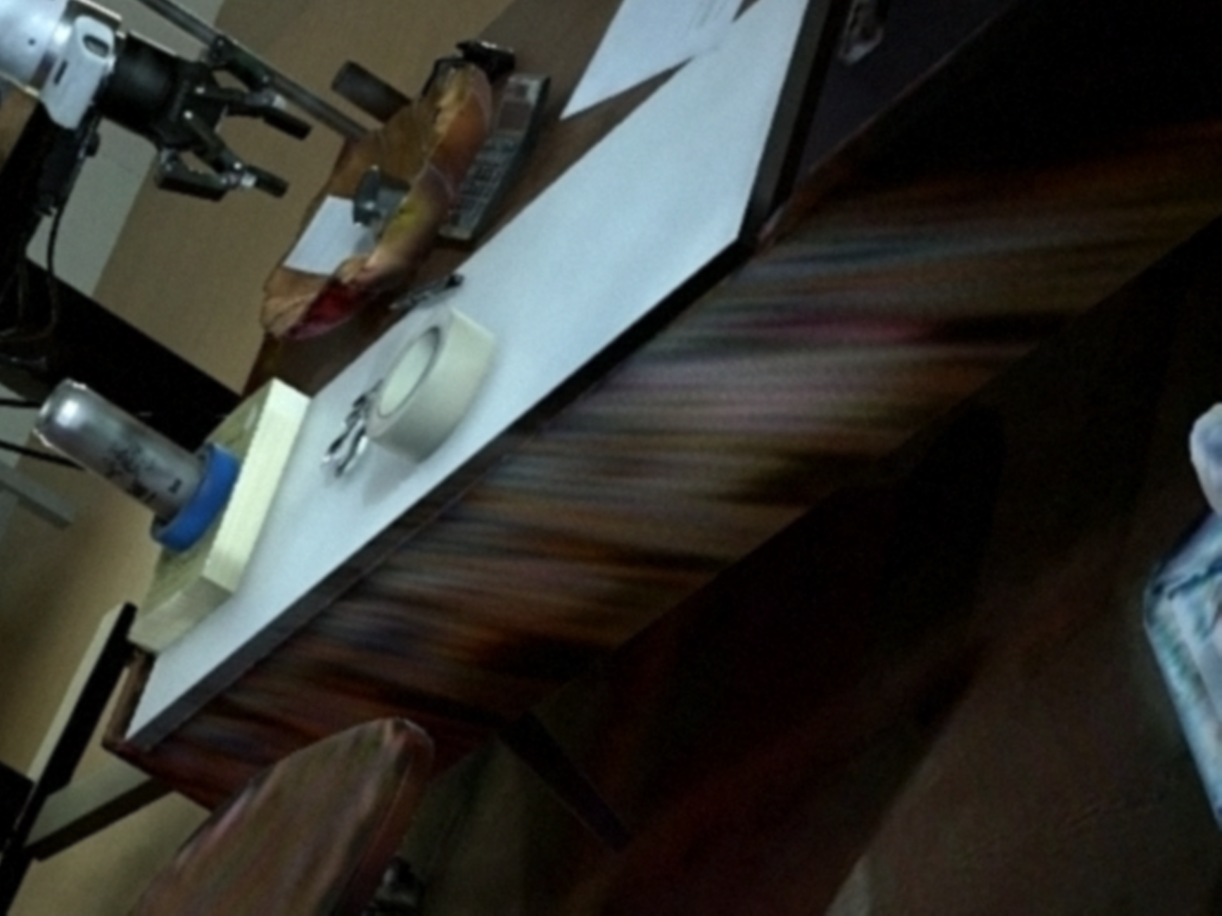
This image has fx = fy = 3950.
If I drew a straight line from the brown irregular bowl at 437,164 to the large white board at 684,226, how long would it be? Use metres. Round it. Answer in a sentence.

As the crow flies, the brown irregular bowl at 437,164 to the large white board at 684,226 is 0.5 meters.

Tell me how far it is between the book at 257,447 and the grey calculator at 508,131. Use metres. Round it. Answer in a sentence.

In the real scene, the book at 257,447 and the grey calculator at 508,131 are separated by 0.3 meters, point to point.

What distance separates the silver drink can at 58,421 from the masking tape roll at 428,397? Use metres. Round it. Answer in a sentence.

The segment joining the silver drink can at 58,421 and the masking tape roll at 428,397 has a length of 0.4 meters.

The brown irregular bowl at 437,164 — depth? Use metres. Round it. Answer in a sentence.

The estimated depth of the brown irregular bowl at 437,164 from the camera is 3.2 meters.

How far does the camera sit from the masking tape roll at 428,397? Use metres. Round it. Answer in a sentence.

The z-distance from the camera to the masking tape roll at 428,397 is 2.9 meters.

